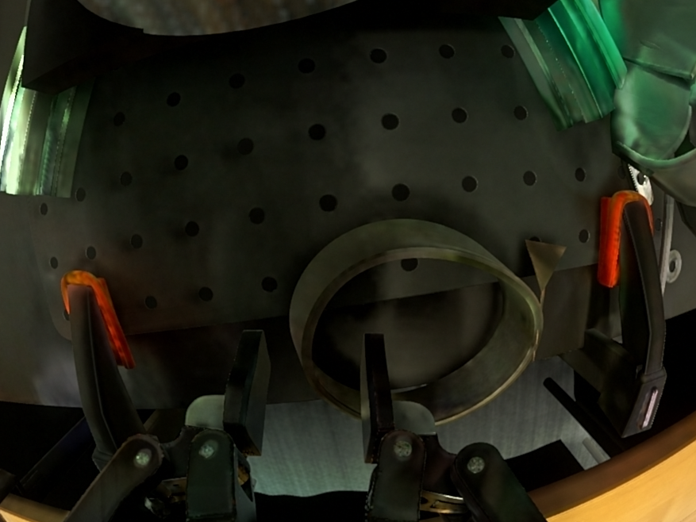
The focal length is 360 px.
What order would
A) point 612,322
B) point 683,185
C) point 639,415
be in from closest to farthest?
point 683,185 < point 639,415 < point 612,322

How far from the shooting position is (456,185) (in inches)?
4.85

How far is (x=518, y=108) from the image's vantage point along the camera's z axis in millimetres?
118

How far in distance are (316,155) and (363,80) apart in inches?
1.26

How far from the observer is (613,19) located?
0.296 feet

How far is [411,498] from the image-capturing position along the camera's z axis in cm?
6.8

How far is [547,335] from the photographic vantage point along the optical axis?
149 millimetres

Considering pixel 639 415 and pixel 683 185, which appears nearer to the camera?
pixel 683 185

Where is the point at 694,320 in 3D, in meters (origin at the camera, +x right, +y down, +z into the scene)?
(0.761, 0.119, 0.516)

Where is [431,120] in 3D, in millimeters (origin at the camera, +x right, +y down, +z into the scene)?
(30, -50, 119)

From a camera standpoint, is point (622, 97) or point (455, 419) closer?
point (622, 97)

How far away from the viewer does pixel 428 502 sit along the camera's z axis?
78 mm

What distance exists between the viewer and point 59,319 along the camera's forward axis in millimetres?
130

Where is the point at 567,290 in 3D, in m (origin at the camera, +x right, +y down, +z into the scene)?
(0.103, 0.013, 0.145)

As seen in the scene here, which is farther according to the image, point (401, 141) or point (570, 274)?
point (570, 274)

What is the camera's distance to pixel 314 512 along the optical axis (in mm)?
1067

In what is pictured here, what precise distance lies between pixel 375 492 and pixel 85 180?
15.3 cm

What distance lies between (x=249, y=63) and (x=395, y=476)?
13.7 centimetres

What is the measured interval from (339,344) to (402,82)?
0.348 ft

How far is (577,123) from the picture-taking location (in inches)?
4.67

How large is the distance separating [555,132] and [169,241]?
0.16 metres

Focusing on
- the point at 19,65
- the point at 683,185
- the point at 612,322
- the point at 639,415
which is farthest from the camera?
the point at 612,322

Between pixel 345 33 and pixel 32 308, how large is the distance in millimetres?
206
